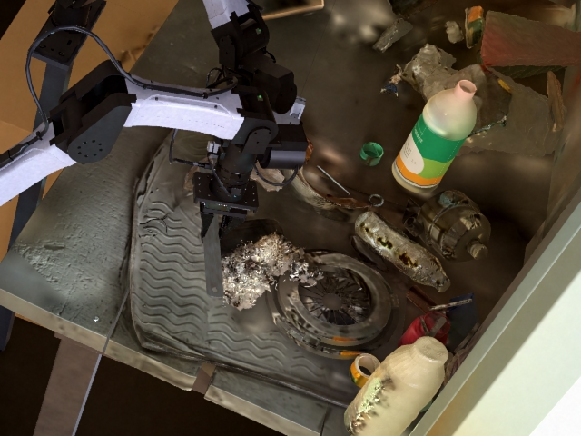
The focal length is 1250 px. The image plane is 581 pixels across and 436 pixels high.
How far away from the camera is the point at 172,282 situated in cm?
206.4

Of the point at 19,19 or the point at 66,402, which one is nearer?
the point at 66,402

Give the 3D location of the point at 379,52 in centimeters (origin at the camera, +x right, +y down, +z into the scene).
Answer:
(18.5, -34.3, 258.7)

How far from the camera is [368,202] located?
2.318 metres

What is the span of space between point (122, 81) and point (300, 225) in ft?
1.908

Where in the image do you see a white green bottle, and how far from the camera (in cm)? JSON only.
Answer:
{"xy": [429, 168], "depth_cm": 231.7}

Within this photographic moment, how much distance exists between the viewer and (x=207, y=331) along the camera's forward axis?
2023mm

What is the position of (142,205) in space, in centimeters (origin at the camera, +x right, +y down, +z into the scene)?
(-25.4, -2.1, 215.0)

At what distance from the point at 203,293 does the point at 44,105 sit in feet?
2.127

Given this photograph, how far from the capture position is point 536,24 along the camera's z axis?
256.5cm

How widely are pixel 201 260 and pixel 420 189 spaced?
1.584ft

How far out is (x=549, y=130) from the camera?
2550mm

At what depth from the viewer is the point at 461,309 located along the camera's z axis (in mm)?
2091

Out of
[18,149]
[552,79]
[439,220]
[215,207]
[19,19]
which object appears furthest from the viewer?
[19,19]

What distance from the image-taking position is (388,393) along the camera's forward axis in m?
1.854

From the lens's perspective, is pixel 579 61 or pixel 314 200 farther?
pixel 579 61

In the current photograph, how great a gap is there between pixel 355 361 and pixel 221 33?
579mm

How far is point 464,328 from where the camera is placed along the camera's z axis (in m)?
2.109

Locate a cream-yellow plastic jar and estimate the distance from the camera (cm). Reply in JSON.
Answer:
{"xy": [405, 388], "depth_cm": 182.7}
